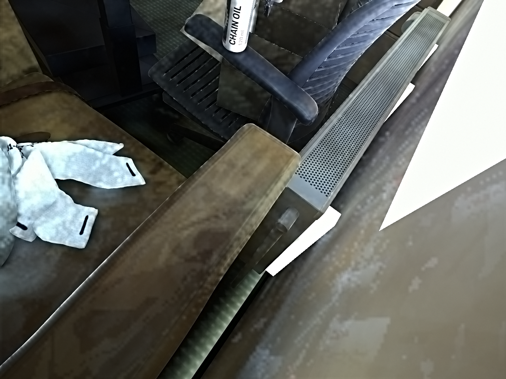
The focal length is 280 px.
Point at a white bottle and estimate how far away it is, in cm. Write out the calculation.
Position in the image: (237, 31)
Endpoints: (224, 23), (250, 26)
Span in pixels = √((250 − 224)² + (26 − 23)²) = 26 px
Physical span ≈ 3.8 cm
Distance = focal length × physical span / span in pixels = 280 × 3.8 / 26 = 40.9 cm
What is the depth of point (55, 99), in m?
0.658
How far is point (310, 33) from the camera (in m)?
0.828
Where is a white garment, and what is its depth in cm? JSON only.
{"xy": [48, 220], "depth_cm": 47.9}
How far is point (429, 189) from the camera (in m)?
0.328
